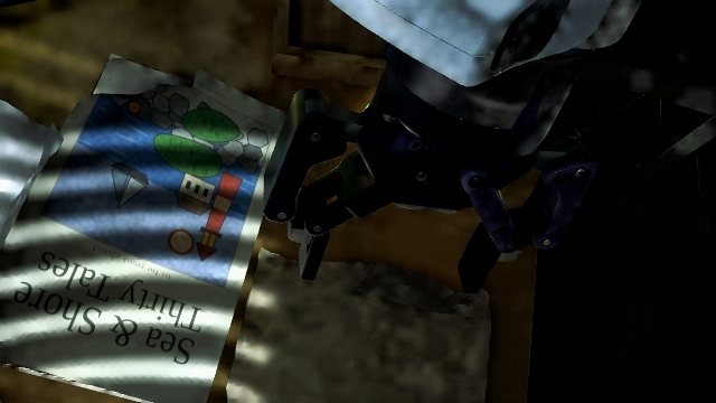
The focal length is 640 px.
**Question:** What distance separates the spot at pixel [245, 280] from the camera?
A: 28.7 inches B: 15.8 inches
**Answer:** B

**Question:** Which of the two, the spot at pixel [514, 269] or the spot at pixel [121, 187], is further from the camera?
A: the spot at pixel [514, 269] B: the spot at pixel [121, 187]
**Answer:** A

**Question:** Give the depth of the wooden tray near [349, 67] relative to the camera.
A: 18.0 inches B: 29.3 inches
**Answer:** A

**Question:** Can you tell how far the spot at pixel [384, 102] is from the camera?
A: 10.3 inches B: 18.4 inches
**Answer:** A

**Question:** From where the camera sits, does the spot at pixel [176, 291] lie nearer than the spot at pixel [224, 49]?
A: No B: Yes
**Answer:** B

